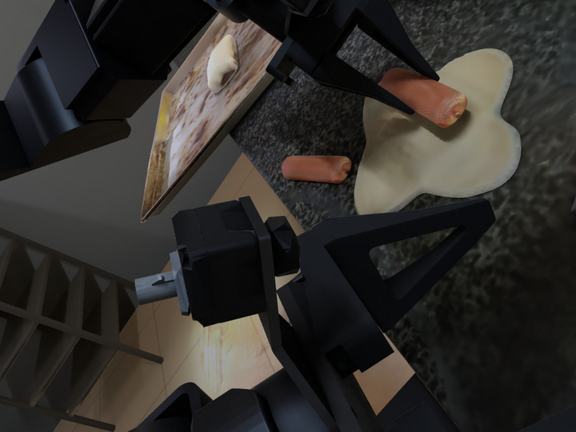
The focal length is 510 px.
- Please tell me the depth of the rolled dough pastry near (219, 68) as seen from the camera. Use meters.
- 0.83 meters.
- Which is further into the scene, the surface at (475, 409) or the surface at (516, 119)?
- The surface at (516, 119).
- At what distance from the camera does the surface at (106, 68) appear, in meters?
- 0.47 meters.
- Pick the farther one: the surface at (171, 116) or the surface at (528, 36).
- The surface at (171, 116).
- How far away does the surface at (327, 114) sit from the point where this was shot, in meters?
- 0.52 meters.
- Quick check: how far is the surface at (327, 114) from the rolled dough pastry near (219, 68), in meters?
- 0.36 meters.
- The surface at (575, 238) — depth, in meters?
- 0.26 meters.
